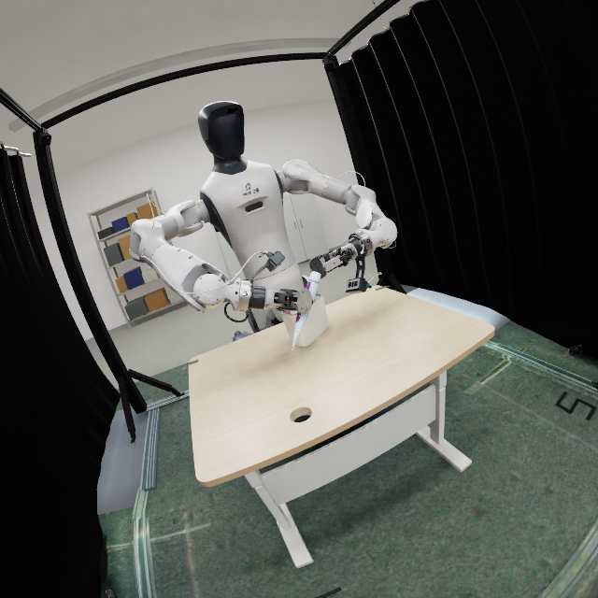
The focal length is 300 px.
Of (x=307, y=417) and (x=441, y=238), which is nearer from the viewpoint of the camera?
(x=307, y=417)

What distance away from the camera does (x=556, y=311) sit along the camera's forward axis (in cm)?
120.8

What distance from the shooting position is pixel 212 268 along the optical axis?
0.704 metres

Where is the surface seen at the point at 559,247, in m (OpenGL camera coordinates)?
(1.325, 0.264, -1.090)

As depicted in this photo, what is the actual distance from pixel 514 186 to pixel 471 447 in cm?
131.2

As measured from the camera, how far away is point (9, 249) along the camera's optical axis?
1.141 meters

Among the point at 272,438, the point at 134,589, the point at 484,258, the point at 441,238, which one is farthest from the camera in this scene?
the point at 441,238

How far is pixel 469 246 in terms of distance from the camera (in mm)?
1745

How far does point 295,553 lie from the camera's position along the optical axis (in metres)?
0.717

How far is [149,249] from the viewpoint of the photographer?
0.721 meters

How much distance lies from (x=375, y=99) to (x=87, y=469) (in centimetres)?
308.1

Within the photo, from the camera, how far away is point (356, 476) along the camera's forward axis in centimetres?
100.4

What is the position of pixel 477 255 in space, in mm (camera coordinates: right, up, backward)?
(1186, 288, -1713)

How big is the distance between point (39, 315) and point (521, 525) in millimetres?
2510

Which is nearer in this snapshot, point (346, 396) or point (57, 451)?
point (346, 396)

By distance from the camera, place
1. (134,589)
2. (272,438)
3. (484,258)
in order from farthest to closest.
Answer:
(484,258) > (134,589) > (272,438)

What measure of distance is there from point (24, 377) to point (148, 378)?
0.833 meters

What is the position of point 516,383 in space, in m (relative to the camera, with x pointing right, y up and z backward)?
(1.052, -0.409, -1.132)

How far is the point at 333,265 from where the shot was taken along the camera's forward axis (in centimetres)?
73.7

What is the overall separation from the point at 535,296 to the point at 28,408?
2.772m

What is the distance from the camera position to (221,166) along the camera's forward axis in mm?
1041

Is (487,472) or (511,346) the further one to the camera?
(511,346)

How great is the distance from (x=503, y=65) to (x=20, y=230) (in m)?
2.943
